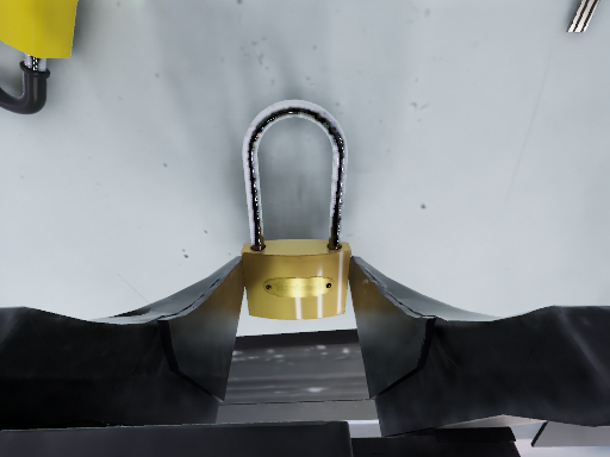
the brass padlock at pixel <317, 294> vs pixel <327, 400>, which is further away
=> My answer is pixel <327, 400>.
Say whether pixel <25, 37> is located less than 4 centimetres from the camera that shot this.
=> No.
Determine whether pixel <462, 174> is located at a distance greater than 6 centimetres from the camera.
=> Yes.
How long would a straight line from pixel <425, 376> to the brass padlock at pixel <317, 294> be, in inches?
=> Close to 3.1 inches.
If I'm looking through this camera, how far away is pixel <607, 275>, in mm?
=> 171 millimetres.
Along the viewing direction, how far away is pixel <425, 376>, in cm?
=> Roughly 6.6 centimetres from the viewpoint.
